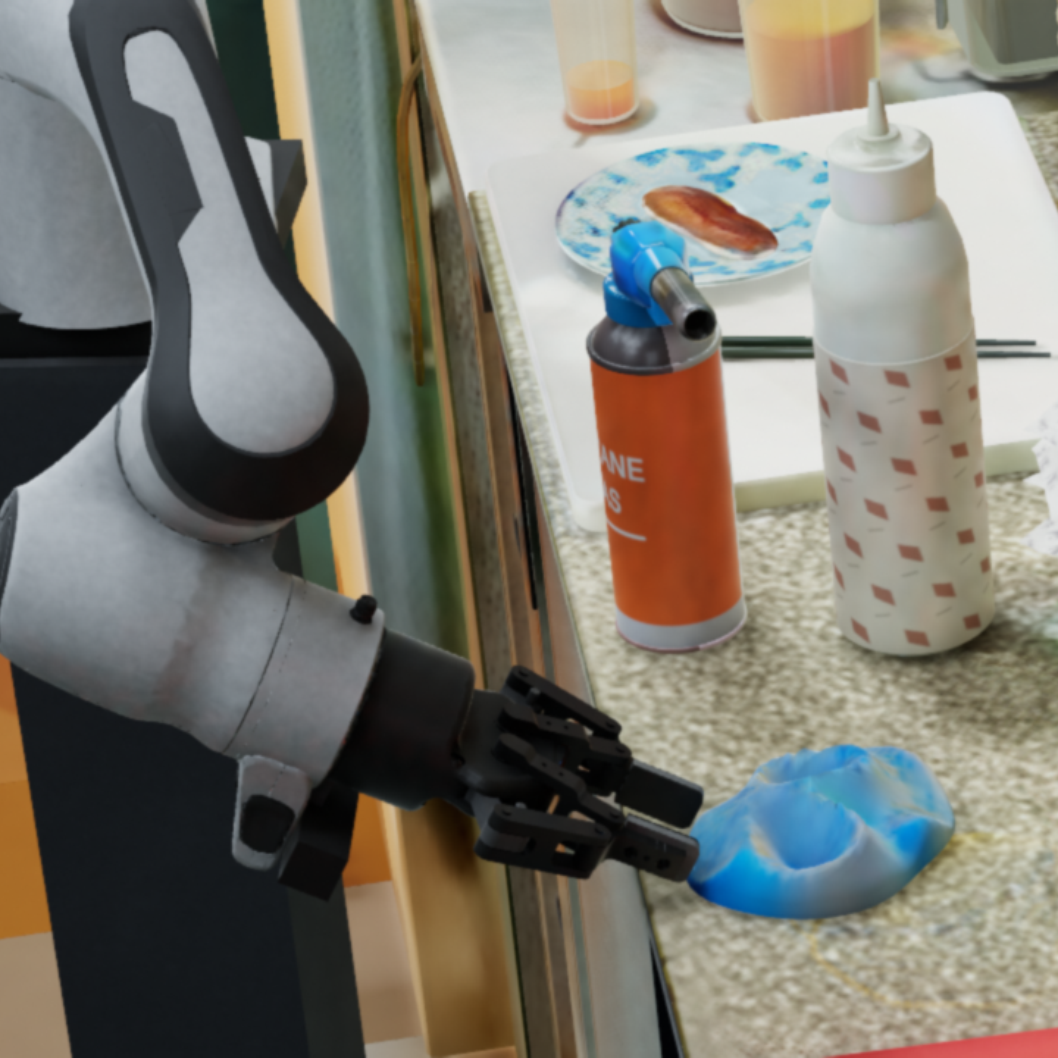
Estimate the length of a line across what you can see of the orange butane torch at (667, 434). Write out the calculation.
Actual size ≈ 6.3 cm
Opposite edges: (598, 441), (728, 429)
Size in the image = √((728 - 598)² + (441 - 429)²) = 131 px
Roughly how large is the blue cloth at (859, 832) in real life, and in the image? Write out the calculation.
Actual size ≈ 12.2 cm
Opposite edges: (690, 832), (953, 832)
Size in the image = 953 - 690 = 263 px
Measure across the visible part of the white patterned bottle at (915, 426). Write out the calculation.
Actual size ≈ 7.7 cm
Opposite edges: (821, 434), (981, 421)
Size in the image = √((981 - 821)² + (434 - 421)²) = 161 px
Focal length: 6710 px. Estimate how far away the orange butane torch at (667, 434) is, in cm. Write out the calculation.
Distance = focal length · actual size / size in the image = 6710 · 6.3 / 131 = 322.7 cm
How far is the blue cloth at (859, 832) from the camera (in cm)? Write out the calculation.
Distance = focal length · actual size / size in the image = 6710 · 12.2 / 263 = 311.3 cm
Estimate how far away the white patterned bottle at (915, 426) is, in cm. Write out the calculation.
Distance = focal length · actual size / size in the image = 6710 · 7.7 / 161 = 320.9 cm
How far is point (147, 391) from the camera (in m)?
2.973
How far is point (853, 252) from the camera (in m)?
3.168
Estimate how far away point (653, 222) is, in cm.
321.0
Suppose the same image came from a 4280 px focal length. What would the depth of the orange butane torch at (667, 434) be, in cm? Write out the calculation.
Distance = focal length · actual size / size in the image = 4280 · 6.3 / 131 = 205.8 cm
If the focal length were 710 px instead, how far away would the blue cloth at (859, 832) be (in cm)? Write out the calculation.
Distance = focal length · actual size / size in the image = 710 · 12.2 / 263 = 32.9 cm
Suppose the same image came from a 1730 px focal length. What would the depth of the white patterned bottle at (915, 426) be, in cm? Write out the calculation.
Distance = focal length · actual size / size in the image = 1730 · 7.7 / 161 = 82.7 cm
